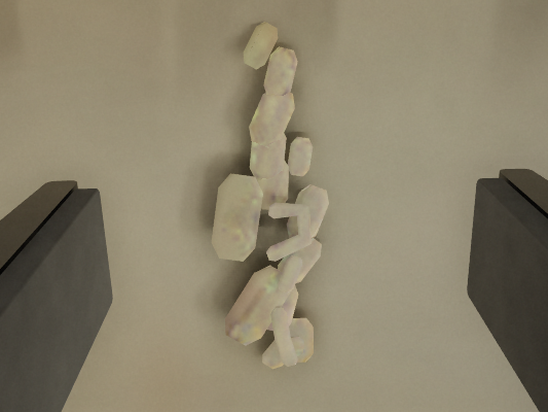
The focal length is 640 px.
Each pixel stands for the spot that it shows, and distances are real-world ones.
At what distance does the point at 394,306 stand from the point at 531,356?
7.0 centimetres

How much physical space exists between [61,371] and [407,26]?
0.09 m

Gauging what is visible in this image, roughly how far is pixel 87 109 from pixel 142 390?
6.4 centimetres

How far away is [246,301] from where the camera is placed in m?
0.13

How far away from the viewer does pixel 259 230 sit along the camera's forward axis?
0.435 feet

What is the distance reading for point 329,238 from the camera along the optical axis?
0.13 metres

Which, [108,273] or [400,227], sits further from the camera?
[400,227]

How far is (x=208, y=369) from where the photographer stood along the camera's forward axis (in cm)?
14.3

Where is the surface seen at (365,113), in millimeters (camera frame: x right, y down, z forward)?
(18, -18, 125)

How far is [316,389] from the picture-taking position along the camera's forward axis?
145 millimetres

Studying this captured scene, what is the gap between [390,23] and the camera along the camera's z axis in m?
0.12

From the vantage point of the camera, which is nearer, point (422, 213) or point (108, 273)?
point (108, 273)

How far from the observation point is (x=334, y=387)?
0.477 feet

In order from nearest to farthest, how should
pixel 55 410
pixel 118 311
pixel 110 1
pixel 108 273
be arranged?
1. pixel 55 410
2. pixel 108 273
3. pixel 110 1
4. pixel 118 311

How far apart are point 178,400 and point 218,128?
64 mm

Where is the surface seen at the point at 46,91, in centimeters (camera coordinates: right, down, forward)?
(-4.4, -2.2, 12.2)

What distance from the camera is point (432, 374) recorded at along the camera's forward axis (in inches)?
5.70
